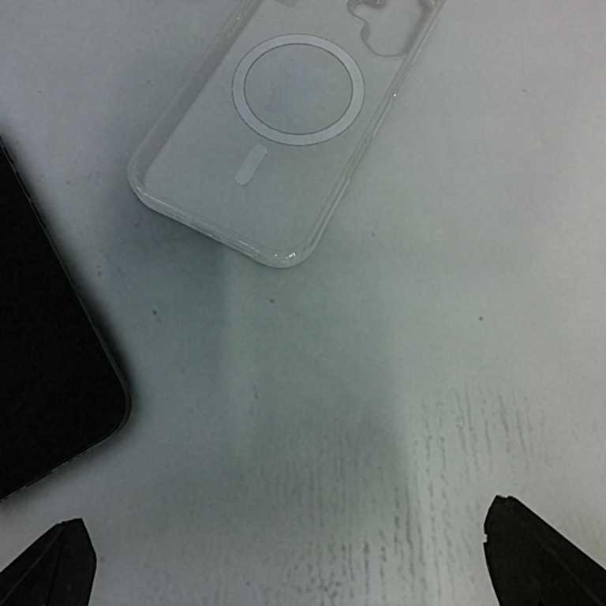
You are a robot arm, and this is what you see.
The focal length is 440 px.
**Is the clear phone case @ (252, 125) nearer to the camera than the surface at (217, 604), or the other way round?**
The surface at (217, 604), by the look of it.

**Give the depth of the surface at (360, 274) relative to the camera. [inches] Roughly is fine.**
I'd say 7 inches.

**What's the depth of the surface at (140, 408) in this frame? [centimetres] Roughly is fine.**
Close to 15 centimetres.

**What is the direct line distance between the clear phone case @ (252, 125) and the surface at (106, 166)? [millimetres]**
They're about 60 millimetres apart.

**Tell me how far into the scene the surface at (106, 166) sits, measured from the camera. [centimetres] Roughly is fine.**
About 17 centimetres.

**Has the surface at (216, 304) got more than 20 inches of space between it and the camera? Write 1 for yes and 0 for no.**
0

